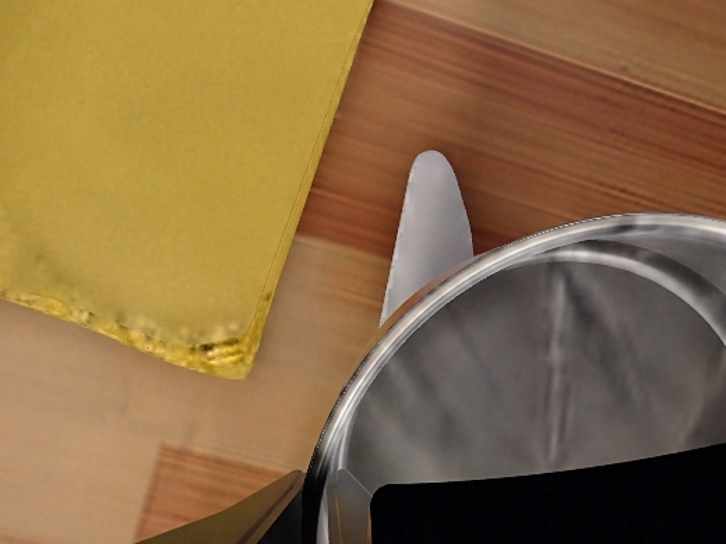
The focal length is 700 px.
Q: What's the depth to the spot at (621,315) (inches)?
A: 5.1 inches.
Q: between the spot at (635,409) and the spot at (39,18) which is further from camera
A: The spot at (39,18).
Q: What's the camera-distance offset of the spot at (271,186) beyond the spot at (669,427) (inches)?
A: 1.3 inches.
